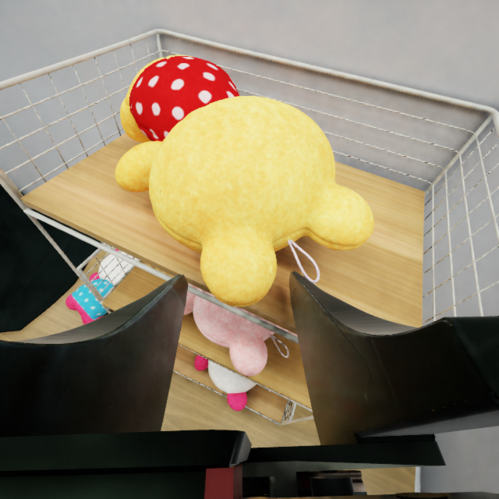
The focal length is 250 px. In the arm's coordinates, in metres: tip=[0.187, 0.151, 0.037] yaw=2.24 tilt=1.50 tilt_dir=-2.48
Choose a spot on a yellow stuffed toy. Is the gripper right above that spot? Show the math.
Yellow stuffed toy: pixel (212, 186)
Spot straight below the gripper: (234, 288)
Error right in the image ≈ -0.013 m
Error up in the image ≈ 0.014 m
Image right, in the arm's axes = (cos(yaw), sin(yaw)) = (cos(2.24), sin(2.24)) = (-0.620, 0.784)
Image up, in the arm's axes = (-sin(yaw), cos(yaw)) = (-0.784, -0.620)
Move = error right · image right + error up · image up = -0.013 · (-0.620, 0.784) + 0.014 · (-0.784, -0.620) = (-0.003, -0.019) m
New position = tip + move = (0.187, 0.151) + (-0.003, -0.019) = (0.184, 0.132) m
Distance to move = √((-0.003)² + (-0.019)²) = 0.019 m
Lined up (within 0.02 m)? 0.019 < 0.02, so yes
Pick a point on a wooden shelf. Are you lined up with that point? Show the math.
Wooden shelf: pixel (86, 192)
Spot straight below the gripper: (234, 288)
Error right in the image ≈ -0.114 m
Error up in the image ≈ 0.080 m
Image right, in the arm's axes = (cos(yaw), sin(yaw)) = (cos(2.24), sin(2.24)) = (-0.620, 0.784)
Image up, in the arm's axes = (-sin(yaw), cos(yaw)) = (-0.784, -0.620)
Move = error right · image right + error up · image up = -0.114 · (-0.620, 0.784) + 0.080 · (-0.784, -0.620) = (0.008, -0.139) m
New position = tip + move = (0.187, 0.151) + (0.008, -0.139) = (0.195, 0.012) m
Distance to move = √(0.008² + (-0.139)²) = 0.139 m
Lined up (within 0.02 m)? 0.139 ≥ 0.02, so no
